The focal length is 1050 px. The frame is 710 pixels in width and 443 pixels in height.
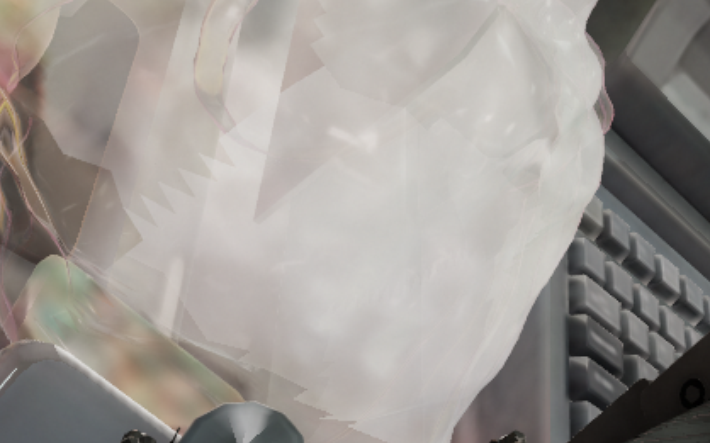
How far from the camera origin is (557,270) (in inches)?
16.12

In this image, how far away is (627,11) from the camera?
469 millimetres

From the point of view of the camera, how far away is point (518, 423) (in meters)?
0.37

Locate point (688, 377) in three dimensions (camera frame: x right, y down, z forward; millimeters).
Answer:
(52, 25, 164)

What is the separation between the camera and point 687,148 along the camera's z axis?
0.48 metres

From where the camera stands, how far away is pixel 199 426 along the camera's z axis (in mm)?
85

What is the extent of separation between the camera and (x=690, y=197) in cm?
50.4

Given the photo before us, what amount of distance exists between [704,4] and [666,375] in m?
0.34

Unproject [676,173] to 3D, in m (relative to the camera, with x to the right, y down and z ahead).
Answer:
(0.152, -0.022, 0.494)

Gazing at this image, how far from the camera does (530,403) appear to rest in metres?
0.37

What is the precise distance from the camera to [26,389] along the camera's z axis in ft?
0.70

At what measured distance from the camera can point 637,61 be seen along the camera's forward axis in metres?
0.46

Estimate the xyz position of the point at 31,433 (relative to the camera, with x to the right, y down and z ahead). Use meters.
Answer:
(-0.065, 0.042, 0.209)
